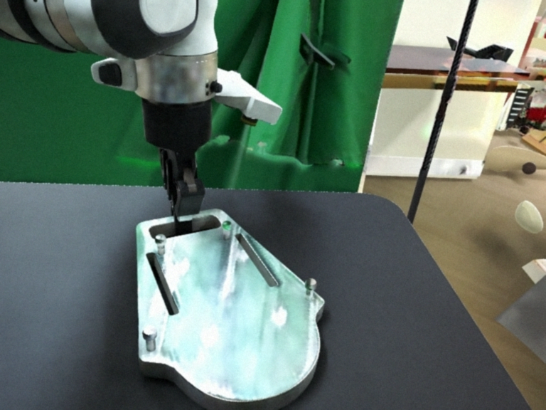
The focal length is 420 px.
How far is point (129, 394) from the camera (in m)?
0.35
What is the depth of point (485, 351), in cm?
42.9
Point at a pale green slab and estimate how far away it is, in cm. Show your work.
Position in the image: (271, 316)
Edge pixels: (138, 311), (323, 307)
Span in pixels = sqrt((323 - 138)^2 + (311 - 307)^2) = 185 px
True span ≈ 18.3 cm
Depth = focal length * true span / span in pixels = 420 * 18.3 / 185 = 41.5 cm
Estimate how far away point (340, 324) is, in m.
0.44
